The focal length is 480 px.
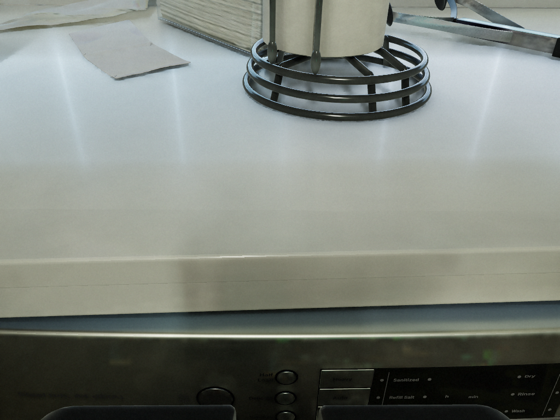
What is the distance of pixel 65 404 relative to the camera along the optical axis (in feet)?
0.937

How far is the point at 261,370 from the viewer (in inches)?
10.59

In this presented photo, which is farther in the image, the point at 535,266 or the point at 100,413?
the point at 535,266

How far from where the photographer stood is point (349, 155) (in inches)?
12.93

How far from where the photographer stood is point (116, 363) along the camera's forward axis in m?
0.265

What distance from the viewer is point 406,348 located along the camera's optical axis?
0.861 ft

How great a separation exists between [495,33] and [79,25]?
1.664ft

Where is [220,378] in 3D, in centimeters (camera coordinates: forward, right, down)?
(27.2, -3.4, 9.5)

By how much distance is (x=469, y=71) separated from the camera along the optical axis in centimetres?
48.6

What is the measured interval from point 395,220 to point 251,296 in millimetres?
89

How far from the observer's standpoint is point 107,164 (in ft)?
1.020

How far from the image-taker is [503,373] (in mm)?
278

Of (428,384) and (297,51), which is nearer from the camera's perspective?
(428,384)

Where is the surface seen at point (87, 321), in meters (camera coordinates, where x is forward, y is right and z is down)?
(0.260, -0.104, 0.060)

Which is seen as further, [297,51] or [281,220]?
[297,51]

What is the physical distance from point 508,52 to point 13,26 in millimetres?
587

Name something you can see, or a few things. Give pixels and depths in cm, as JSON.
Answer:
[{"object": "wire paper towel holder", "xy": [403, 74], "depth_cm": 37.4}, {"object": "black grabber", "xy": [512, 36], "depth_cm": 54.6}, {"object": "paper napkin", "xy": [140, 56], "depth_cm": 49.9}]

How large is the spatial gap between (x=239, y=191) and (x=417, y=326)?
4.96 inches
